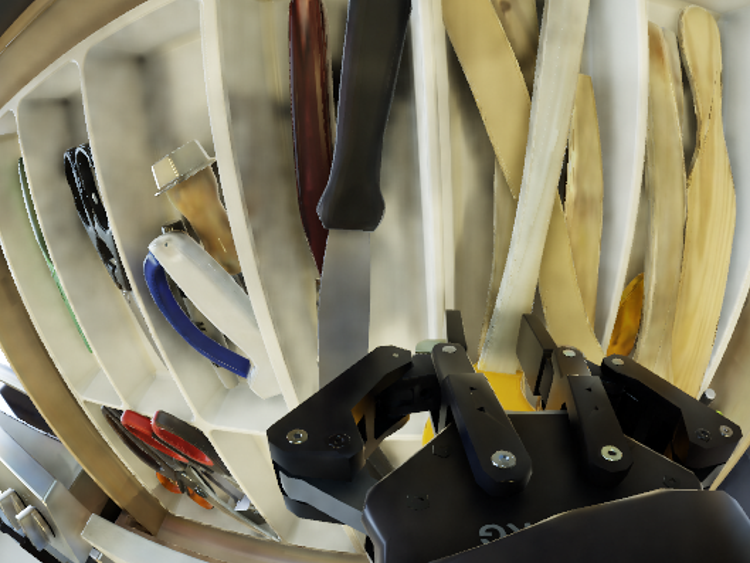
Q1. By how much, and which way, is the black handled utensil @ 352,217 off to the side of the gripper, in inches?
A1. Left by 2.5 in

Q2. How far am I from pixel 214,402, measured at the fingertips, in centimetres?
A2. 22.3 cm

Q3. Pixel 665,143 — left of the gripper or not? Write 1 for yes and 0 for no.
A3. 0

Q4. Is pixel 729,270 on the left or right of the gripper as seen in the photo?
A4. Right

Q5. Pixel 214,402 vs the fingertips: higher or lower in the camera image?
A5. Lower

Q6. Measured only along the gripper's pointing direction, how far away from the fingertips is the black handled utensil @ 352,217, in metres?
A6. 0.014 m

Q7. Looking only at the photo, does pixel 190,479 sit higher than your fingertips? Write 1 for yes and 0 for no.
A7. 0

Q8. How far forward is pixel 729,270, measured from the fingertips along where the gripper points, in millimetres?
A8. 14 mm

